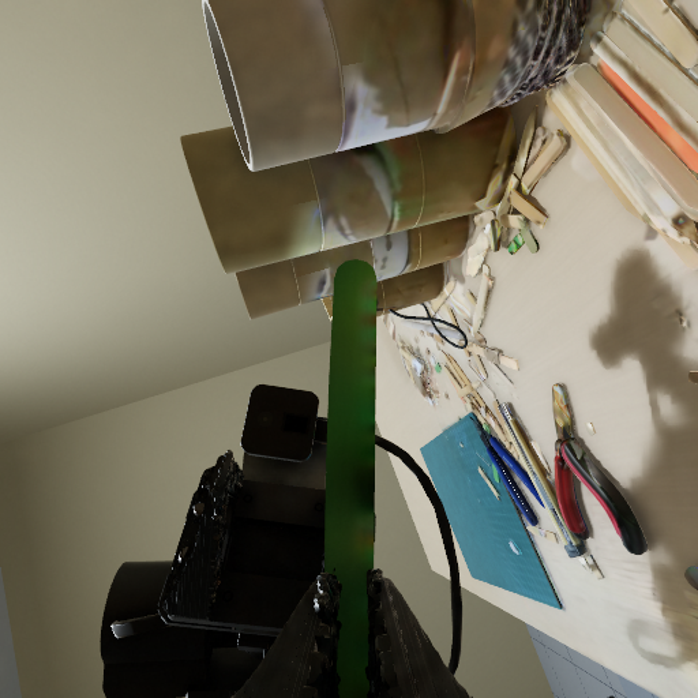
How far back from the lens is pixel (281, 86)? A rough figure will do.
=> 20 centimetres
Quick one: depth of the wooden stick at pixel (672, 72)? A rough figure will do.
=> 20 centimetres
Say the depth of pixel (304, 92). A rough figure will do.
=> 20 centimetres
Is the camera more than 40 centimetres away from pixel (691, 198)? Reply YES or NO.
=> NO
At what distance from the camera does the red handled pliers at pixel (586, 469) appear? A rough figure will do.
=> 33 centimetres
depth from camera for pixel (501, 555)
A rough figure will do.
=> 58 centimetres
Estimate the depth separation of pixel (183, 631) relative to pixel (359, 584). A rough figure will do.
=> 18 centimetres
